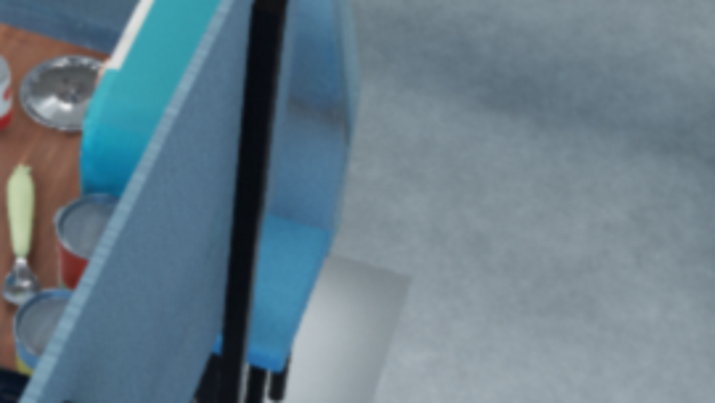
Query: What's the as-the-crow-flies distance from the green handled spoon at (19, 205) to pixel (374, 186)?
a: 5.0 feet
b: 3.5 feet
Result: b
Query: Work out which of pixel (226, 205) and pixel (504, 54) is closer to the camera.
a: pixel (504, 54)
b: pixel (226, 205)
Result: b
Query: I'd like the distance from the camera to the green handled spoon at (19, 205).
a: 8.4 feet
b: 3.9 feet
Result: b
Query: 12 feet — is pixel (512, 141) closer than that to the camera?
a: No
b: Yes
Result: b
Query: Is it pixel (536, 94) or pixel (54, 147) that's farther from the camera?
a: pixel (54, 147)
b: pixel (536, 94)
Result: b
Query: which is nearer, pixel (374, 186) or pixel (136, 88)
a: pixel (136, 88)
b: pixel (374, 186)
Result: a
